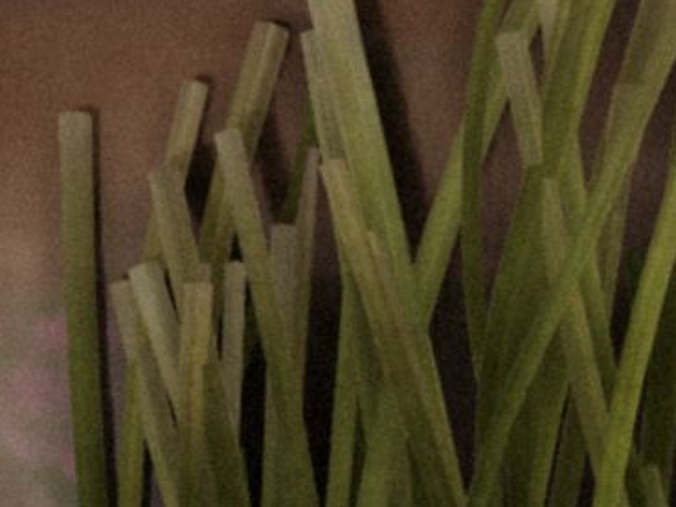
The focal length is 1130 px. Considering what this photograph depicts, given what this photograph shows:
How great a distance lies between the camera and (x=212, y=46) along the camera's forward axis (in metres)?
0.133

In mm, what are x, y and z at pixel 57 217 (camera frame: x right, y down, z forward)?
(-33, -4, 132)

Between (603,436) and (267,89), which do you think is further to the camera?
(267,89)

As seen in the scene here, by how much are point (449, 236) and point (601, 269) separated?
0.017 metres

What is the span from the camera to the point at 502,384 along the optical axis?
11.0 centimetres

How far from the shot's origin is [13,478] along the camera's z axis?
12.9cm

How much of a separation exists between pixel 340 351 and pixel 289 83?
33 millimetres

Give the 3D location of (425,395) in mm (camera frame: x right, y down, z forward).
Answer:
(9, 15, 116)

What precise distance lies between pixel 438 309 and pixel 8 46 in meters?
0.060

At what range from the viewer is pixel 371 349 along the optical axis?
0.399 ft

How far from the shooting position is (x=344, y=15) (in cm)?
12.3

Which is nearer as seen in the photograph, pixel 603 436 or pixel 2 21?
pixel 603 436

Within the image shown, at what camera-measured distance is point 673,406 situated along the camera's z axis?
0.118 m

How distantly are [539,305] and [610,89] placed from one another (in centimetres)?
3.3

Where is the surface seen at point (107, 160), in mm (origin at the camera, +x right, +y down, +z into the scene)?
(-27, -11, 132)

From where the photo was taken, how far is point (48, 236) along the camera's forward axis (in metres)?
0.132

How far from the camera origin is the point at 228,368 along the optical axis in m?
0.125

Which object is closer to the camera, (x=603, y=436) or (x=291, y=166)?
(x=603, y=436)

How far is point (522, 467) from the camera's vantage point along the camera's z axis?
0.364ft
